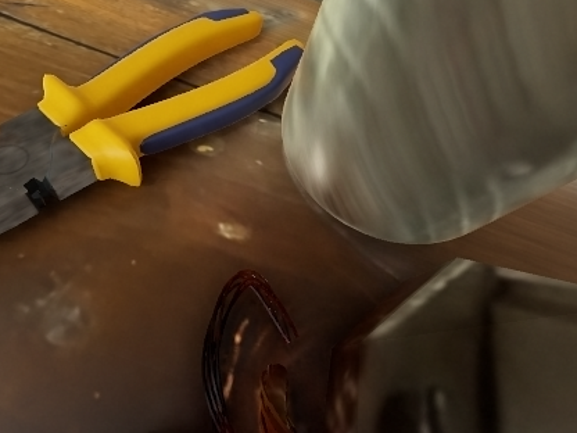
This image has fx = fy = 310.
camera proximity the yellow handled pliers at x=68, y=157 vs point x=289, y=65	The yellow handled pliers at x=68, y=157.
point x=515, y=178 observed depth	97 mm.
closer: point x=160, y=110 or point x=286, y=57	Point x=160, y=110.
dist point x=441, y=376 to the yellow handled pliers at x=68, y=157	132 mm.
point x=441, y=376 z-depth	91 mm.
further back: point x=151, y=88 or point x=527, y=161	Point x=151, y=88.
